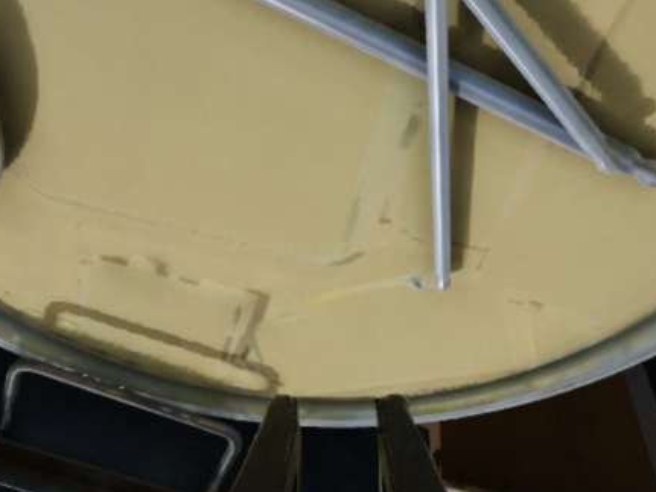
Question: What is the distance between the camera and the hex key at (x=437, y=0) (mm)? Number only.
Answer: 160

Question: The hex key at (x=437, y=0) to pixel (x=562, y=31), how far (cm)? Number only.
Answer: 4.3

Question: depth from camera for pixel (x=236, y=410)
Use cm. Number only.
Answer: 29.3

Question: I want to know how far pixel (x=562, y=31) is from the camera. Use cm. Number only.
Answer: 17.7

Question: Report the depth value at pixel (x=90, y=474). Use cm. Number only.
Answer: 29.7

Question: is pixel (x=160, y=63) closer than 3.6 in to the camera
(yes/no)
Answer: no

